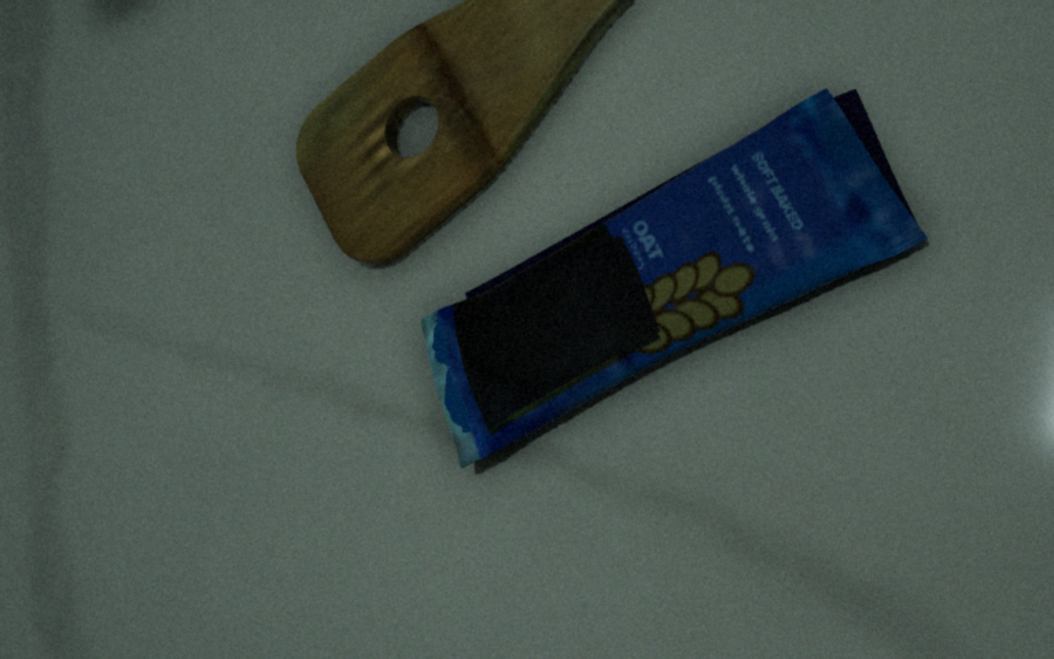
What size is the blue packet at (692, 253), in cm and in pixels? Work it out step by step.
Real span ≈ 13.7 cm
Opposite edges: (435, 381), (886, 158)
Span in pixels = √((886 - 435)² + (381 - 158)²) = 503 px
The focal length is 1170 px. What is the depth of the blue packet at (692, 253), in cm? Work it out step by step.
Depth = focal length × real span / span in pixels = 1170 × 13.7 / 503 = 31.9 cm
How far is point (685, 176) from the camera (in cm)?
31.3
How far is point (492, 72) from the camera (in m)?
0.348
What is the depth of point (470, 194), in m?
0.350
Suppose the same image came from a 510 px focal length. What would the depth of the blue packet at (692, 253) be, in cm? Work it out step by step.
Depth = focal length × real span / span in pixels = 510 × 13.7 / 503 = 13.9 cm
